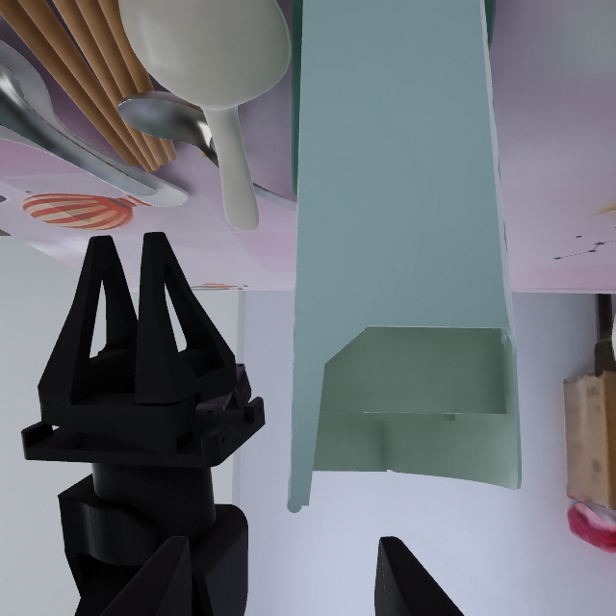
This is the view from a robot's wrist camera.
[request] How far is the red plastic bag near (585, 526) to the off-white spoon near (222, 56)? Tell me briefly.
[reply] Just about 1.481 m.
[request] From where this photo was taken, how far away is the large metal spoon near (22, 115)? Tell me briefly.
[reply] 0.253 m.
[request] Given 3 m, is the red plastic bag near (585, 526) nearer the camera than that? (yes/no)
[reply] Yes
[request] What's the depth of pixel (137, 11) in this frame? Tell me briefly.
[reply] Close to 0.182 m.
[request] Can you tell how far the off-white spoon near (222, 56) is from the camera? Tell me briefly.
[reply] Estimated at 0.184 m.
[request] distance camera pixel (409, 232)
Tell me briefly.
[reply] Somewhere near 0.139 m.
